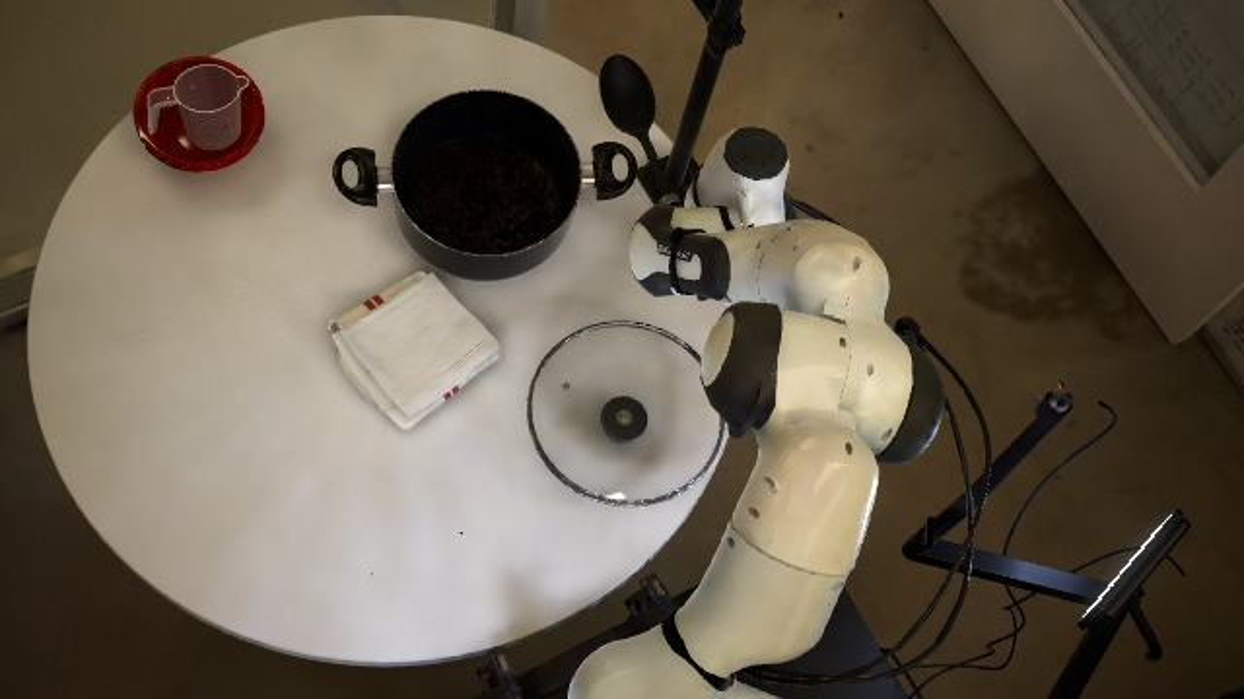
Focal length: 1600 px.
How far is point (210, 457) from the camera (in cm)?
194.5
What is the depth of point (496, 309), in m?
2.073
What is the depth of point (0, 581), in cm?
257.0
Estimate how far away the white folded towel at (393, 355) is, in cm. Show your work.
Real size ≈ 17.2 cm
Edge pixels: (355, 386), (460, 302)
Size in the image = √((460 − 355)² + (386 − 302)²) = 134 px
Depth = focal length × real size / size in the image = 1600 × 17.2 / 134 = 205.4 cm
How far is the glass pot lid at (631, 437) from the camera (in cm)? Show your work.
Real size ≈ 24.7 cm
Edge pixels: (589, 326), (656, 504)
Size in the image = √((656 − 589)² + (504 − 326)²) = 190 px
Depth = focal length × real size / size in the image = 1600 × 24.7 / 190 = 208.0 cm
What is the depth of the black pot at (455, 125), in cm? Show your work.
Real size ≈ 25.5 cm
Edge pixels: (427, 105), (555, 252)
Size in the image = √((555 − 427)² + (252 − 105)²) = 195 px
Depth = focal length × real size / size in the image = 1600 × 25.5 / 195 = 209.2 cm
